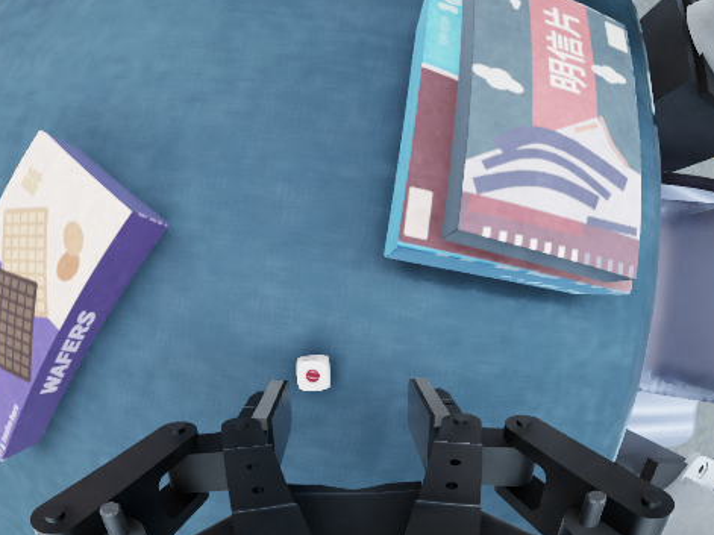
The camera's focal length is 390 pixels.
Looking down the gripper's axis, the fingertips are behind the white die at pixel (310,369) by 5.8 cm.
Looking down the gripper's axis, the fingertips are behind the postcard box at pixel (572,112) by 0.9 cm.
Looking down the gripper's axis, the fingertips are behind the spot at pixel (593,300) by 7.8 cm.
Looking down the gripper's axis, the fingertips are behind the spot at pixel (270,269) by 8.2 cm.
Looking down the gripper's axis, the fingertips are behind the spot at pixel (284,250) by 8.3 cm.
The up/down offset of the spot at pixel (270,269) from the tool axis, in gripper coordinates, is 4.7 cm up.
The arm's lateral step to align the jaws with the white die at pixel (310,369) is 2.0 cm to the left.
